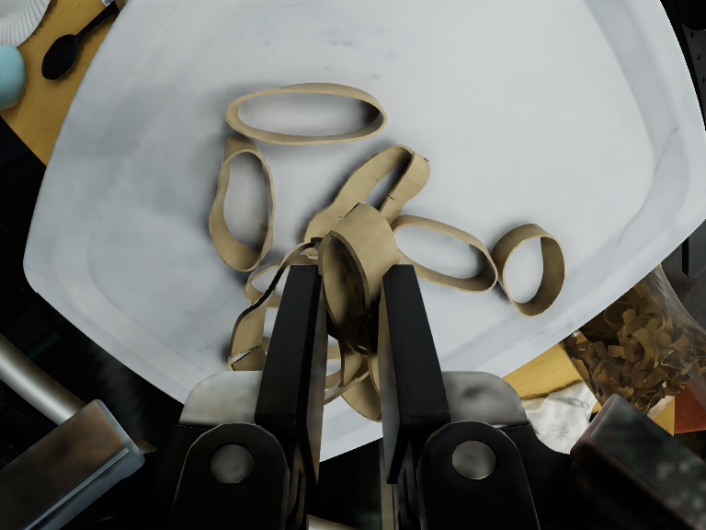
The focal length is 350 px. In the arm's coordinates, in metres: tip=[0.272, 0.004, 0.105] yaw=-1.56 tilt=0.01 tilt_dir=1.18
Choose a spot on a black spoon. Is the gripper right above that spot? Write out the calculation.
Black spoon: at (58, 56)
Going straight down, the gripper lands at: (355, 191)
Error right in the image ≈ -0.285 m
Error up in the image ≈ 0.103 m
Image right, in the arm's axes = (cos(yaw), sin(yaw)) = (cos(-1.56), sin(-1.56)) = (0.011, -1.000)
Image up, in the arm's axes = (-sin(yaw), cos(yaw)) = (1.000, 0.011)
Move = error right * image right + error up * image up = -0.285 * (0.011, -1.000) + 0.103 * (1.000, 0.011) = (0.100, 0.286) m
Goal = tip + move = (0.272, 0.004) + (0.100, 0.286) = (0.372, 0.290) m
Distance to move = sqrt(0.100^2 + 0.286^2) = 0.303 m
Lined up (within 0.02 m)? 0.303 >= 0.02, so no
